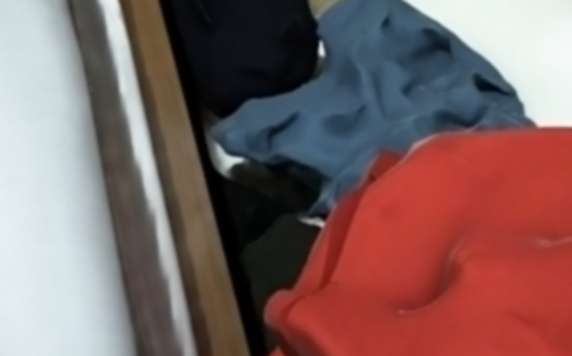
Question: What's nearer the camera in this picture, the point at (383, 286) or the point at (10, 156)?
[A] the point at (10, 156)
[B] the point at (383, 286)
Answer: [A]

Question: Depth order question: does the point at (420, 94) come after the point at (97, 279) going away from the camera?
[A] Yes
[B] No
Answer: [A]

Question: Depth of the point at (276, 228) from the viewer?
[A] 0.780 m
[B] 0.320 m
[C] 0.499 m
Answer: [A]

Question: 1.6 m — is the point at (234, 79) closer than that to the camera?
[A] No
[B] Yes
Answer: [B]

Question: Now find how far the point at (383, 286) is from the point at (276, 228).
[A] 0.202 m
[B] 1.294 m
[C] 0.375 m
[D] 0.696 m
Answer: [C]

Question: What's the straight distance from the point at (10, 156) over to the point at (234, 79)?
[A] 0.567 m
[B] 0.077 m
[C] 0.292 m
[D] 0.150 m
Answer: [A]

